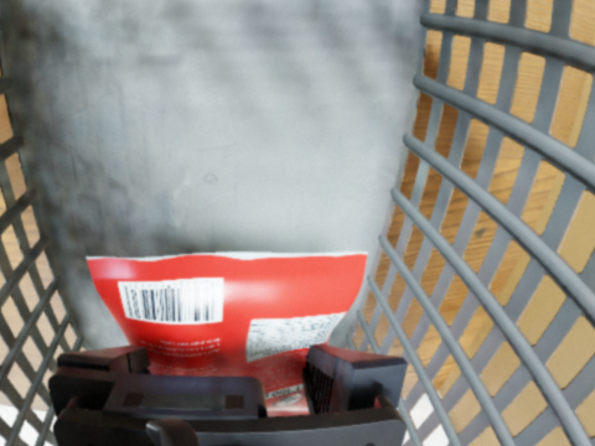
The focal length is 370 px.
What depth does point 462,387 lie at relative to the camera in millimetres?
163

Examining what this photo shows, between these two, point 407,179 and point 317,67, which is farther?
point 407,179

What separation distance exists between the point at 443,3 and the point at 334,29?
0.095 metres

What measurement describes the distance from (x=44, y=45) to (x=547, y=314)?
1.542ft

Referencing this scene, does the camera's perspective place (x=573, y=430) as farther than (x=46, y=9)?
No

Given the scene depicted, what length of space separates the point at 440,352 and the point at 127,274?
0.535 feet

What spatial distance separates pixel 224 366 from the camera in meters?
0.154

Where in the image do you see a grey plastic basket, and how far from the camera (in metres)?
(243, 13), 0.172 metres

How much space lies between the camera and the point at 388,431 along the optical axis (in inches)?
3.60

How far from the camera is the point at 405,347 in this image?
216 mm

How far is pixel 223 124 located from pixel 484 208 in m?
0.145

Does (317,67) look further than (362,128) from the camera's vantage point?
No

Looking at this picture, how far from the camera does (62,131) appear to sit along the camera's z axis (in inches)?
7.24

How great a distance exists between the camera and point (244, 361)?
0.523ft

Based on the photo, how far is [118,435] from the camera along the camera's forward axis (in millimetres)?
78

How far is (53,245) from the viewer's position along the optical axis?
215 mm

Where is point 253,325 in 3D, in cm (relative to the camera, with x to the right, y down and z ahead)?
(-1.7, 4.2, 14.7)

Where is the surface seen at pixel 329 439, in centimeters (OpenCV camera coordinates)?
(1.1, 5.8, 8.8)
